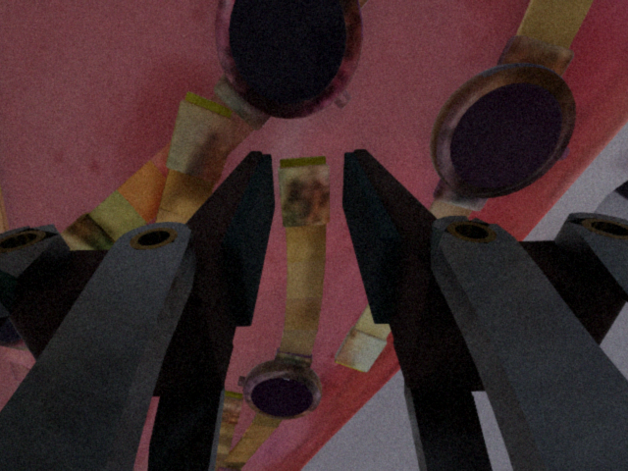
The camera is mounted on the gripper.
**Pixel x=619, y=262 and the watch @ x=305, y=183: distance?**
Around 8.0 centimeters.

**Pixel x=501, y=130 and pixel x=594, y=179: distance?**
Around 10.5 centimeters.

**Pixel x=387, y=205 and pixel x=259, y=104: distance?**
Around 5.0 centimeters.

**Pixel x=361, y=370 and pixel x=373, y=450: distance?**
Around 21.7 centimeters.

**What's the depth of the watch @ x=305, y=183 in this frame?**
Around 10.5 centimeters.

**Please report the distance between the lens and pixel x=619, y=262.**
Around 3.7 centimeters.

